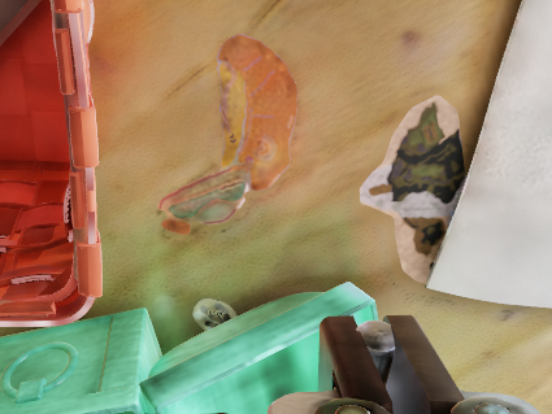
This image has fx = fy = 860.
**Question:** Relative to the camera, is the spot at <68, 404> nearer than the spot at <61, 18>?
**Answer:** no

**Question:** Relative to the camera, is the spot at <431, 377> nearer than the spot at <272, 52>?
**Answer:** yes

**Question:** depth from camera for the spot at <29, 391>
(in inches) A rough figure will do. Don't use digits.
**Answer:** ten inches

**Question:** How far from the camera would you say the spot at <47, 173> is, in inches? A rough figure will do. Don't use digits.
**Answer:** ten inches

